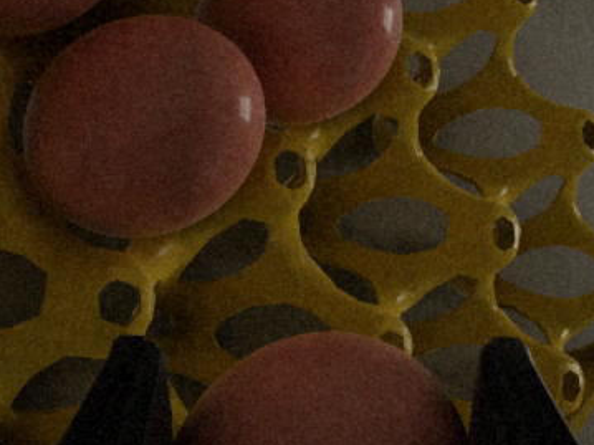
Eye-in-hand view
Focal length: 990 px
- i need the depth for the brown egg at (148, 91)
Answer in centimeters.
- 17.2cm
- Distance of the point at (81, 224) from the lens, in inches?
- 7.7in
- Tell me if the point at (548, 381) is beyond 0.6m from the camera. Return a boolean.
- false
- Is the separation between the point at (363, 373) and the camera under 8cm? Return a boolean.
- false
